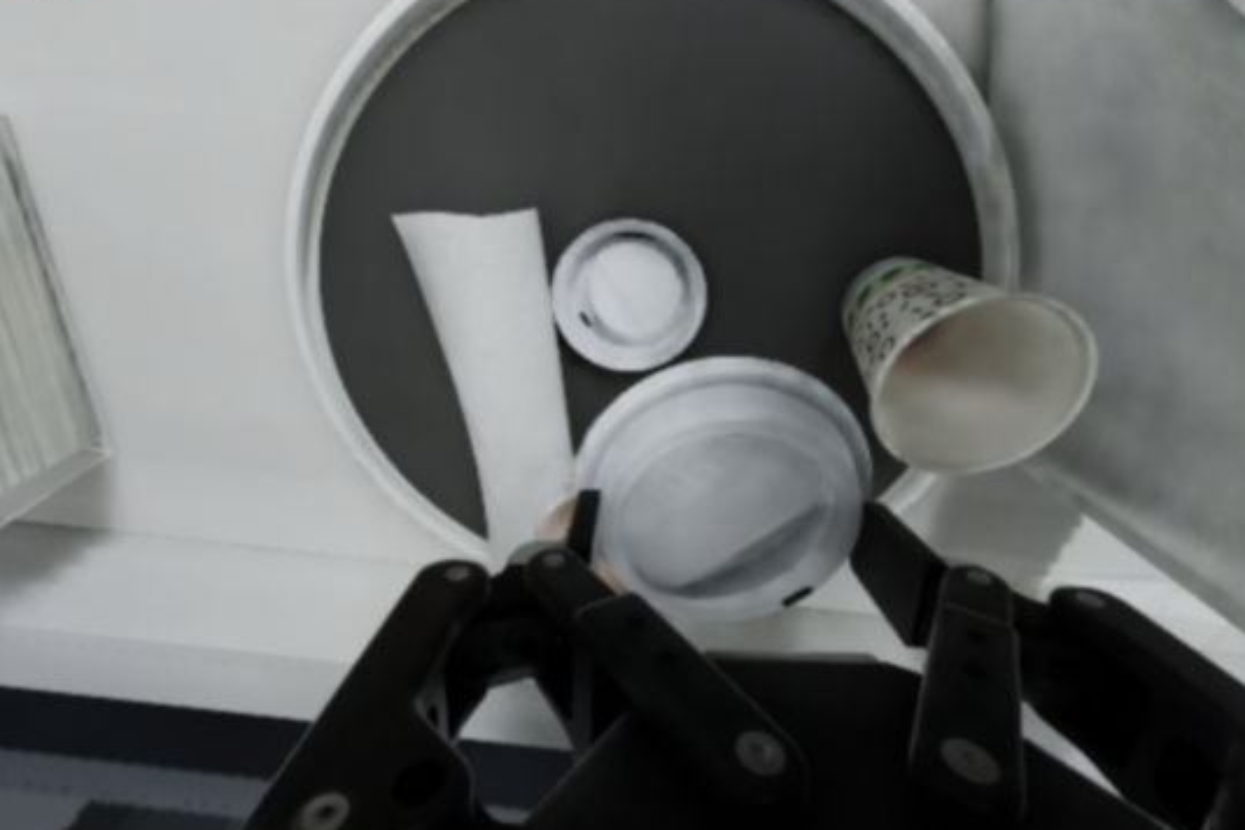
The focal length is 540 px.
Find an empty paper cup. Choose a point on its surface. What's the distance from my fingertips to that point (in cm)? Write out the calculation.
Where the fingertips would meet: pixel (725, 516), depth: about 16.8 cm
Empty paper cup: pixel (933, 336), depth: about 32.6 cm
Forward = object depth - fingertip depth = 32.6 - 16.8 = 15.8 cm
Right of the fingertips: about 15.5 cm
Down from the fingertips: about -7.7 cm
Straight-line distance = sqrt(forward^2 + right^2 + down^2) = sqrt(15.8^2 + 15.5^2 + (-7.7)^2) = 23.4 cm
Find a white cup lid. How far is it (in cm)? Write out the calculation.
Position in the image: (614, 306)
Edges: (552, 294), (705, 294)
Span in the image = 705 - 552 = 153 px
Physical span: about 9.3 cm
Depth = focal length * physical span / span in the image = 540 * 9.3 / 153 = 32.8 cm
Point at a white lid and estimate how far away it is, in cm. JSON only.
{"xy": [670, 490], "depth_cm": 15.1}
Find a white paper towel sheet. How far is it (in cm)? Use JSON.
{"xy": [514, 343], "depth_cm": 31.0}
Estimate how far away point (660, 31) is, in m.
0.267
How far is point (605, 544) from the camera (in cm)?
15.7
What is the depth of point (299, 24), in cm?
29.4
